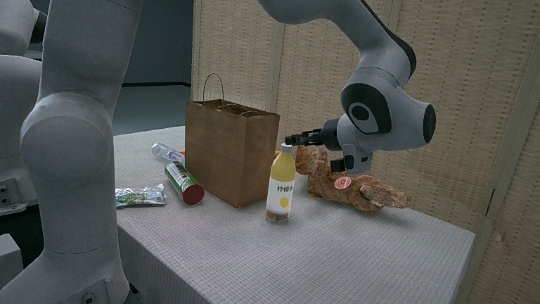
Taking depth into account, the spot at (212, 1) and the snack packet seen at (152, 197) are 1025 mm apart.
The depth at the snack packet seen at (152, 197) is 967 mm.
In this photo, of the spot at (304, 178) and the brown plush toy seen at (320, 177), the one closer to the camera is the brown plush toy seen at (320, 177).
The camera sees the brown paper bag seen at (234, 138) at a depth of 961 mm.
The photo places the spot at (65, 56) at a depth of 431 mm.
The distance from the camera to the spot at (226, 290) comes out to 675 mm.
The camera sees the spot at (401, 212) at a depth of 1104 mm.
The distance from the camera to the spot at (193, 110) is 1065 mm.
